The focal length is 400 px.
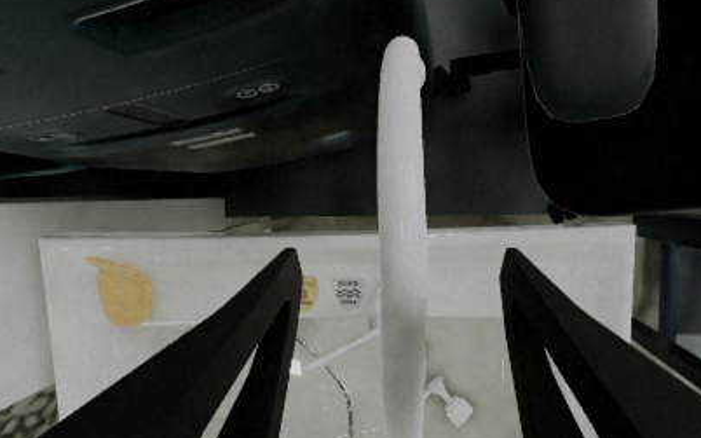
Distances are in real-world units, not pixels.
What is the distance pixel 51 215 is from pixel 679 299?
1305mm

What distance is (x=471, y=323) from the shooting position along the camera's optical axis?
0.61m

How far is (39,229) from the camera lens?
1.915 ft

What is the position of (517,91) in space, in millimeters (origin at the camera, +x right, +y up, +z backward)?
(395, 294, -875)

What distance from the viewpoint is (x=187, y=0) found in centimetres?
28.0

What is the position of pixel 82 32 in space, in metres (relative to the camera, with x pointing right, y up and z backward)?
(-0.160, 0.115, -0.274)

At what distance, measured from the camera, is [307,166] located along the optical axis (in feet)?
3.25

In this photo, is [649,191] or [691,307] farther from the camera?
[691,307]

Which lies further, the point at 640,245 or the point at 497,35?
the point at 640,245

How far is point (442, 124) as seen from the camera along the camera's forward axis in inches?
36.08

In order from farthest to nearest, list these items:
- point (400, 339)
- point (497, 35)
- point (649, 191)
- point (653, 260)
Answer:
point (653, 260), point (497, 35), point (649, 191), point (400, 339)

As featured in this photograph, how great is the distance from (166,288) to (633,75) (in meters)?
0.54

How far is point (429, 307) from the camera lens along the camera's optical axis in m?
0.47

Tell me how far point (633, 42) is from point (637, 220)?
3.521 ft

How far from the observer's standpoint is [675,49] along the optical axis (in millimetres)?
394

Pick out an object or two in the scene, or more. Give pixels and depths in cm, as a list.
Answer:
- white tap lever [375, 334]: 35.1 cm

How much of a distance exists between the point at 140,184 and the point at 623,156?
106.1 cm

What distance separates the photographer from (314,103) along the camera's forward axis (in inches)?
19.59
